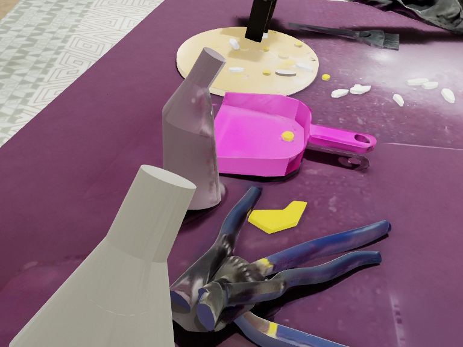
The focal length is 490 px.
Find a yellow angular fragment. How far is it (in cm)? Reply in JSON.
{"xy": [261, 217], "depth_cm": 47.3}
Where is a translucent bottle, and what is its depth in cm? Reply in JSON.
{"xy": [195, 156], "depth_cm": 43.7}
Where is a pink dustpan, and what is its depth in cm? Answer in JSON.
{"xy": [260, 115], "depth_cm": 61.3}
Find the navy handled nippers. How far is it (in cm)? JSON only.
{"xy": [265, 290], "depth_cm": 38.1}
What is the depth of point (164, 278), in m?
0.169
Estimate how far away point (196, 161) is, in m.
0.440
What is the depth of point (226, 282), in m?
0.386
